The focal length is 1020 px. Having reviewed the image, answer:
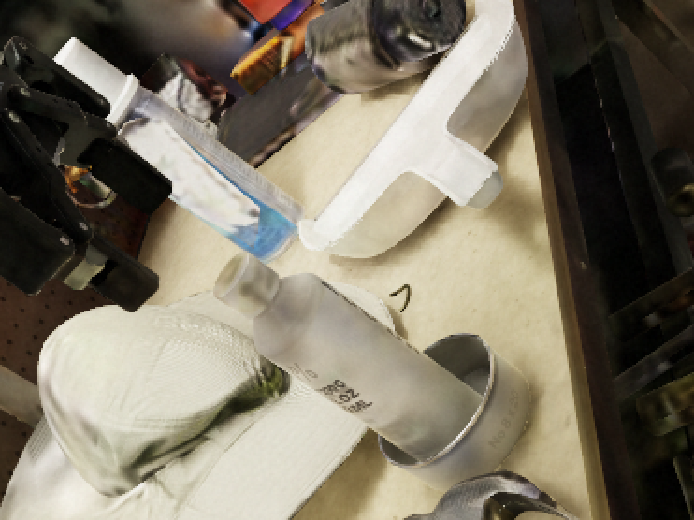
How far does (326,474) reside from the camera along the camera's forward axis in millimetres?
605

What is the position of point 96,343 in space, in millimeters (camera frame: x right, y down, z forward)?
(-177, 59, 712)

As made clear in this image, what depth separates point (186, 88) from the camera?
4.233ft

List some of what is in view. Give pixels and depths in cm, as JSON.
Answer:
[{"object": "grey bottle", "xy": [356, 378], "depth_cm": 52.8}, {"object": "black cylinder", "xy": [347, 42], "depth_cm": 92.0}]

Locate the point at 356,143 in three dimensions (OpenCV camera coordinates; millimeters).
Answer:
(8, -110, 973)

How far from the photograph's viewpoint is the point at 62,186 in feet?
1.41

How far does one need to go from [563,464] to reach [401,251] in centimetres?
29.3

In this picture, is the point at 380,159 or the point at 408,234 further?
the point at 380,159

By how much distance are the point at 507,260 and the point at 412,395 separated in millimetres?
156

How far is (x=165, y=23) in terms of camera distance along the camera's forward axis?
4.219 feet

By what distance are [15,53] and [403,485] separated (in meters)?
0.33

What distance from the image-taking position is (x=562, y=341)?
57.5 cm

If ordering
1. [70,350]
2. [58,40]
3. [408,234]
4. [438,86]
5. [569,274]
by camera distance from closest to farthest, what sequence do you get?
[569,274] → [70,350] → [408,234] → [438,86] → [58,40]

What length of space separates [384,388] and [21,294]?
733 millimetres

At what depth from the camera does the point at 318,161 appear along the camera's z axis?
1020 millimetres

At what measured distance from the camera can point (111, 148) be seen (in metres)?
0.51

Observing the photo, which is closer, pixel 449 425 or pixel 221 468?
pixel 449 425

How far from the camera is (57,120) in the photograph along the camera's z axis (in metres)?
0.49
